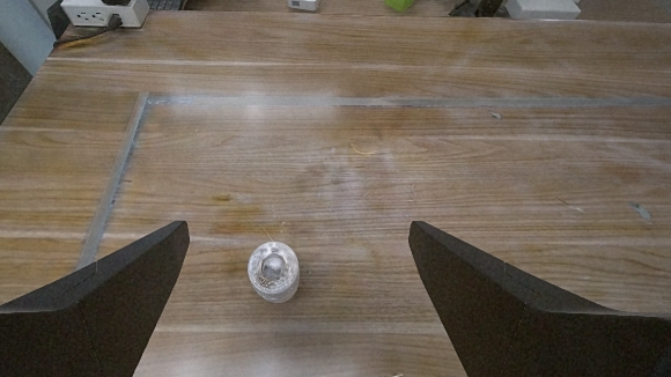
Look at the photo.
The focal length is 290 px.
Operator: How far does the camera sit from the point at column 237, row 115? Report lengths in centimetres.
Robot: 47.1 cm.
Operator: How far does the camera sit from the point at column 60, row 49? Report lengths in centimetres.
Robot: 48.3 cm.
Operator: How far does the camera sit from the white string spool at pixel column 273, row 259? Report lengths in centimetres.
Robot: 28.3 cm.
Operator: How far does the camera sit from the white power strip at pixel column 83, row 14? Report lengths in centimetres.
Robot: 49.4 cm.
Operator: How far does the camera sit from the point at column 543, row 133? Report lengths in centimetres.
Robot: 54.3 cm.
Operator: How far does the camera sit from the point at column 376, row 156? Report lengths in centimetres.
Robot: 47.2 cm.
